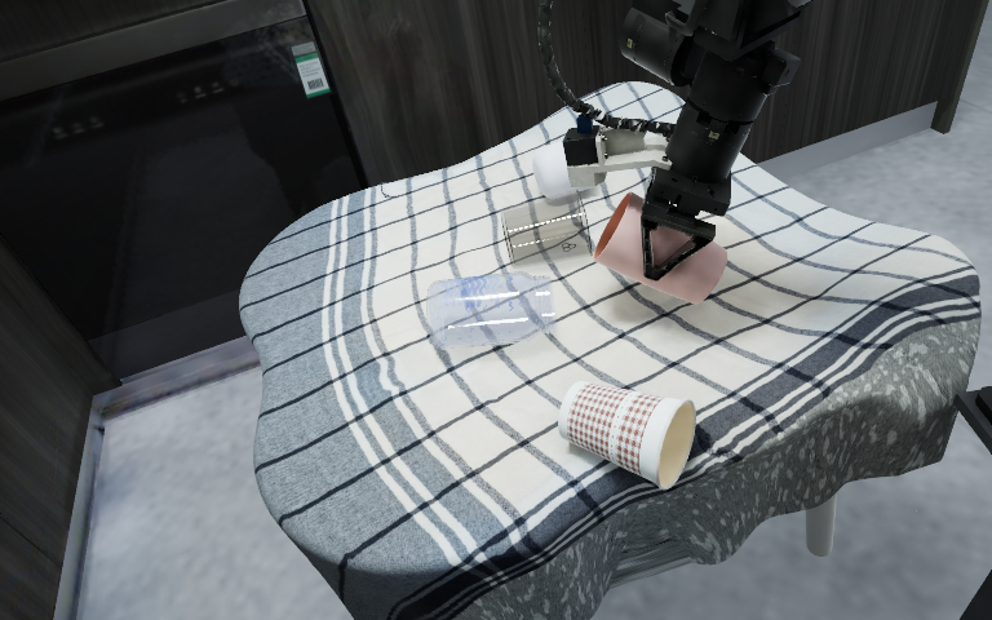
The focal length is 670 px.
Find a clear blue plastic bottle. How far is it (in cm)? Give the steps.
Position in the image: (508, 296)
Endpoints: (427, 316), (553, 303)
Size in pixels = √((553 − 427)² + (316 − 303)²) = 127 px
Real size ≈ 12.2 cm
Depth = focal length × real size ÷ size in pixels = 670 × 12.2 ÷ 127 = 64.4 cm
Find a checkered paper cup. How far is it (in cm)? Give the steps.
Position in the image: (592, 416)
Endpoints: (568, 390), (689, 451)
Size in pixels = √((689 − 568)² + (451 − 390)²) = 136 px
Real size ≈ 11.0 cm
Depth = focal length × real size ÷ size in pixels = 670 × 11.0 ÷ 136 = 54.2 cm
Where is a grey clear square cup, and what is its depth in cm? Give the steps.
Position in the image: (559, 240)
Endpoints: (505, 238), (587, 222)
Size in pixels = √((587 − 505)² + (238 − 222)²) = 84 px
Real size ≈ 9.1 cm
Depth = focal length × real size ÷ size in pixels = 670 × 9.1 ÷ 84 = 72.6 cm
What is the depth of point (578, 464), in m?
0.56
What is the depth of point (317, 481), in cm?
59.5
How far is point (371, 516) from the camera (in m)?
0.56
